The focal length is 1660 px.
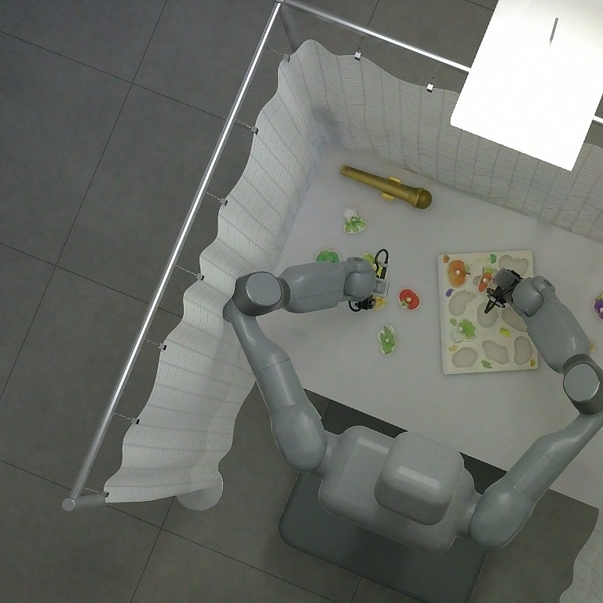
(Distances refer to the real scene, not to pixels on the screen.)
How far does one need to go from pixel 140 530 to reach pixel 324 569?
21.97 inches

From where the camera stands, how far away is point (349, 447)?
3.503 meters

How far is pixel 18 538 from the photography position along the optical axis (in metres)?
4.924

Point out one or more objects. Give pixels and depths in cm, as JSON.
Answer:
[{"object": "gold toy microphone", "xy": [413, 193], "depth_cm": 411.9}]

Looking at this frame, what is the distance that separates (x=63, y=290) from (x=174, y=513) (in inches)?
29.45

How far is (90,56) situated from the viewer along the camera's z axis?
5.039 metres

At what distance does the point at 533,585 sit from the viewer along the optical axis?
15.716 ft

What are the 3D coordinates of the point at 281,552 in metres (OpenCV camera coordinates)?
(-0.059, 0.736, 4.857)

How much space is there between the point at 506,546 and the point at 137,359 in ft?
3.994

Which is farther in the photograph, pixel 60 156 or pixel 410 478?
pixel 60 156

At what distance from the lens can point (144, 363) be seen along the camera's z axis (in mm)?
4940

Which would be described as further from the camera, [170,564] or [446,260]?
[170,564]

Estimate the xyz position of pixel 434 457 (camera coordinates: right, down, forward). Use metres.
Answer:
(0.256, 0.300, 3.186)

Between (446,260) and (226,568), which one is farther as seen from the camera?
(226,568)

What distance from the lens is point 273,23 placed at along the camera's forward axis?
321.9 centimetres

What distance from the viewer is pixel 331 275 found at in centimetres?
373.3

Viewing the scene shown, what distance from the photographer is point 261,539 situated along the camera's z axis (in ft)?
15.962

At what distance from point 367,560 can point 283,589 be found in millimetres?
378
